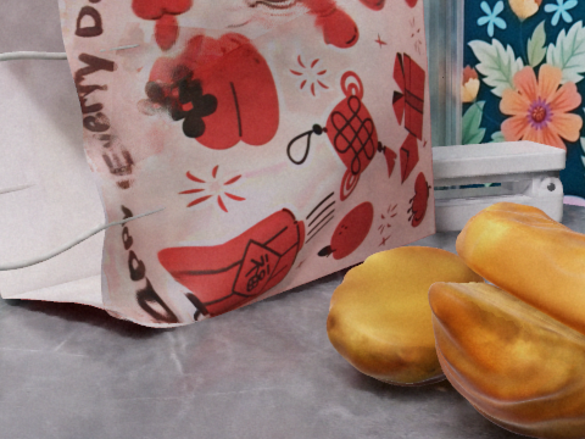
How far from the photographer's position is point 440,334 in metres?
0.337

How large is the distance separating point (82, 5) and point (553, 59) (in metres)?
0.506

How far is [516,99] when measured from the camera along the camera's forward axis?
89.9 cm

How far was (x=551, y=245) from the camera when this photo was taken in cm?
36.7

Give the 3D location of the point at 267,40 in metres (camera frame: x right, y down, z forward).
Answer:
(-0.014, -0.100, 0.560)

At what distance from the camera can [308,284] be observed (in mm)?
605

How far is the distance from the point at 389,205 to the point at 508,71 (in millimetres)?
317

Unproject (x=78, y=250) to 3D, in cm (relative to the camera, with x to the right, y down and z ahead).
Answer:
(-13.3, 1.9, 62.4)

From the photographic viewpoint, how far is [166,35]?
512 millimetres

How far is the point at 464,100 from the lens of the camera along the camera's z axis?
0.943m

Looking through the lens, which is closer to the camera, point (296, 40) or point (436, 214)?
point (296, 40)

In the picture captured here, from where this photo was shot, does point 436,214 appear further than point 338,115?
Yes

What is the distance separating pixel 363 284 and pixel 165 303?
13.7cm

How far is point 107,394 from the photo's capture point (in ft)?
1.434

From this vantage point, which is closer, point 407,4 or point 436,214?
point 407,4

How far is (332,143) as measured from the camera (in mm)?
598

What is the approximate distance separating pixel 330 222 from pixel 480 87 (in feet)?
1.245
